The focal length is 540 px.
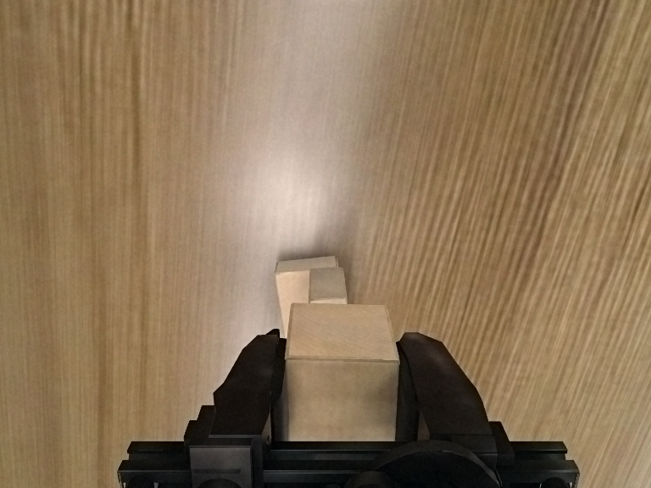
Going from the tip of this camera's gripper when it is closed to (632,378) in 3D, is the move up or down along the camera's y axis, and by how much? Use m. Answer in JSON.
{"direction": "down", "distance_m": 0.033}

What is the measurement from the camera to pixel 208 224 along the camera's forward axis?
0.818 feet

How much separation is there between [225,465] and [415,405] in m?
0.05

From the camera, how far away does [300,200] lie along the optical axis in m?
0.24

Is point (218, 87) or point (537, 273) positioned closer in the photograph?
point (218, 87)

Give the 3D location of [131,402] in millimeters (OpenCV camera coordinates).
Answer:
(-101, 83, 284)

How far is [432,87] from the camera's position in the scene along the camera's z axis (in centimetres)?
22.9

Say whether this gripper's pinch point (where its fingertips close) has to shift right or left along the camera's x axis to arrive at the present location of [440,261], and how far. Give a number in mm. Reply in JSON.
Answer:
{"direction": "right", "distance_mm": 50}

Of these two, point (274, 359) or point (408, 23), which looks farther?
point (408, 23)

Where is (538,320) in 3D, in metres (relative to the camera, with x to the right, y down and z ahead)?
(0.105, 0.038, 0.269)

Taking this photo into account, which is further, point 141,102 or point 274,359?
point 141,102

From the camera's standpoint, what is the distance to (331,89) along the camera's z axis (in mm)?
228

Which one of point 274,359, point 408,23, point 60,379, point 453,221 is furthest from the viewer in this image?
point 60,379

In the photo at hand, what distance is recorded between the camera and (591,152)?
0.784 ft

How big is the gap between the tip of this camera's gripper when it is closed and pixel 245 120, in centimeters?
11.9

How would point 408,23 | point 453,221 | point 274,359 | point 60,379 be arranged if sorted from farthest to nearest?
point 60,379, point 453,221, point 408,23, point 274,359

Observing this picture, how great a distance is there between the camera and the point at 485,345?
10.76 inches

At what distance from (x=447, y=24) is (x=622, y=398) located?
0.21 m

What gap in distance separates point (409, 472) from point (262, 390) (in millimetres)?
40

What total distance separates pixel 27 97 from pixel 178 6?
0.247 feet

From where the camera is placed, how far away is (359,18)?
0.717 feet

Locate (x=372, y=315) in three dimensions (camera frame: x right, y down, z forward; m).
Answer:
(0.014, 0.022, 0.164)

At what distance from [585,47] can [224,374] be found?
8.80 inches

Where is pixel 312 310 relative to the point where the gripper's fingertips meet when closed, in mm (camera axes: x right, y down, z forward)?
(-8, -16, 2)

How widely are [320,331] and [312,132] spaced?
0.11m

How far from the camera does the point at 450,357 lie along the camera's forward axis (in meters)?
0.14

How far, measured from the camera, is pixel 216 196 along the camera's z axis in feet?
0.80
